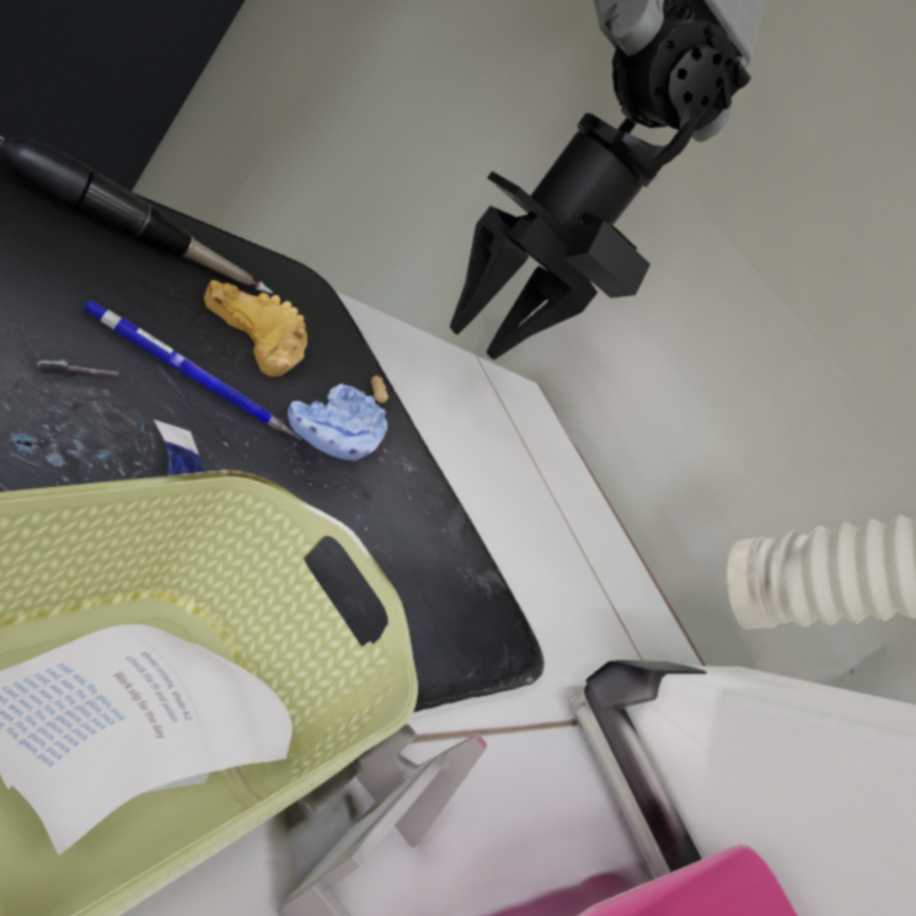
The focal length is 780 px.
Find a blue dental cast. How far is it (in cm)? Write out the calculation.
Position in the image: (344, 426)
Endpoints: (311, 405), (380, 440)
Apparent size = sqrt((380 - 311)^2 + (440 - 405)^2) = 77 px
Actual size: about 5.2 cm
Depth = focal length * actual size / apparent size = 780 * 5.2 / 77 = 52.7 cm
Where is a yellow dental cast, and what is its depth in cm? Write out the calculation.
Position in the image: (262, 320)
Endpoints: (232, 285), (298, 362)
Apparent size = sqrt((298 - 232)^2 + (362 - 285)^2) = 101 px
Actual size: about 6.4 cm
Depth = focal length * actual size / apparent size = 780 * 6.4 / 101 = 49.4 cm
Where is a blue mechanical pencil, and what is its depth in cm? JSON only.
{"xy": [178, 360], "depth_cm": 44.0}
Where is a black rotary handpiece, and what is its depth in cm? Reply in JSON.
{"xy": [64, 186], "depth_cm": 45.2}
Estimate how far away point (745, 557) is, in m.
0.534
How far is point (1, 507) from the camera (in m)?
0.223
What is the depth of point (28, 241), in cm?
42.6
